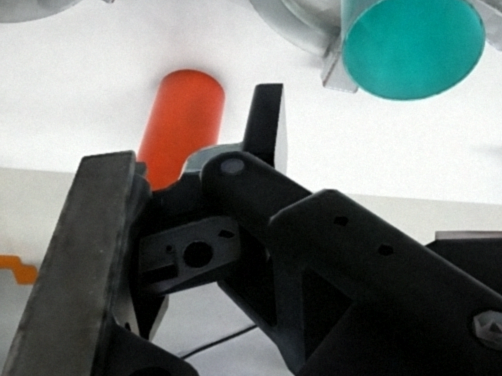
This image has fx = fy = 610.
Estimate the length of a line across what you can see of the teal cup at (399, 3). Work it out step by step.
Real span ~ 4.5 cm
Opposite edges: (341, 3), (473, 3)
Span in the image = 473 - 341 = 132 px
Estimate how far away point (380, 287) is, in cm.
7.9
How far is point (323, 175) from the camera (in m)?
0.369
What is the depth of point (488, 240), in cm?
9.7
